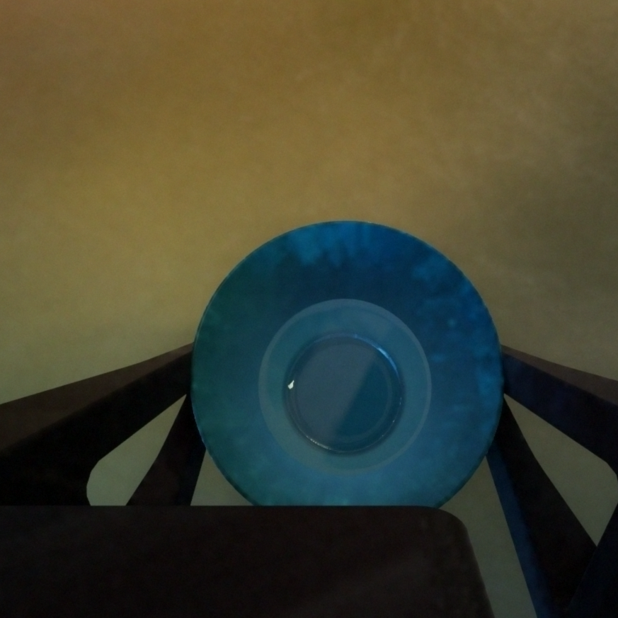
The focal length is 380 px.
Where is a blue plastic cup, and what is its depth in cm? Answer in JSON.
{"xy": [351, 347], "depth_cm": 13.8}
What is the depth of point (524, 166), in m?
0.211
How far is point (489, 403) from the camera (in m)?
0.092
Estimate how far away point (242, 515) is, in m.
0.036
